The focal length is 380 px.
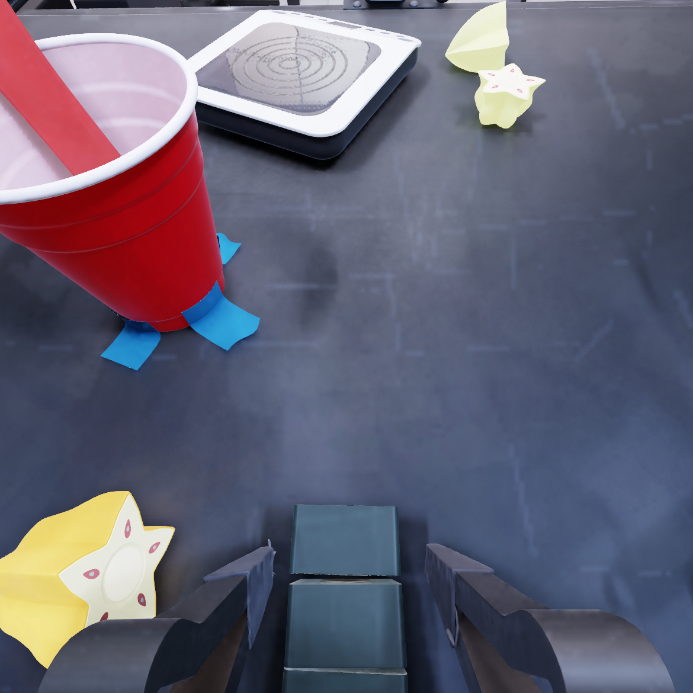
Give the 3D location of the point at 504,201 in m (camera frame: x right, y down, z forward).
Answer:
(0.109, -0.100, 0.262)

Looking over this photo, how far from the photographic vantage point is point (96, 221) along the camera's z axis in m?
0.128

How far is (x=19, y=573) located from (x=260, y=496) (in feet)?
0.270

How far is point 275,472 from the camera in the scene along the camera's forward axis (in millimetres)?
175

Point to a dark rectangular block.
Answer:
(330, 608)

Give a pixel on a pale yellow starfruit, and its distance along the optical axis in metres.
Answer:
(470, 42), 0.328 metres

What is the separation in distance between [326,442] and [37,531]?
4.55 inches

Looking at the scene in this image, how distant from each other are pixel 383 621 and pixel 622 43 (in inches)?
20.59

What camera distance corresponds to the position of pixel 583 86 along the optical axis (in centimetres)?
33.3

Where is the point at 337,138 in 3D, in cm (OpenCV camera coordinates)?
(-0.6, -14.2, 25.8)

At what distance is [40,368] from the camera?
0.663ft

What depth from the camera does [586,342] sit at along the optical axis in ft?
0.680

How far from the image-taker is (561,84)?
335mm

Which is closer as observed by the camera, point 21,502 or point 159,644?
point 159,644

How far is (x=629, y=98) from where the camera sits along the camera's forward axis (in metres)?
0.323

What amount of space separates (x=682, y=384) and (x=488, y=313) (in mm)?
100

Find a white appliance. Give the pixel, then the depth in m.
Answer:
(285, 80), 0.281 m

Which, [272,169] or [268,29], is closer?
[272,169]

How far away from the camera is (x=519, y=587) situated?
152mm

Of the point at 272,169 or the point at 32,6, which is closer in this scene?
the point at 272,169
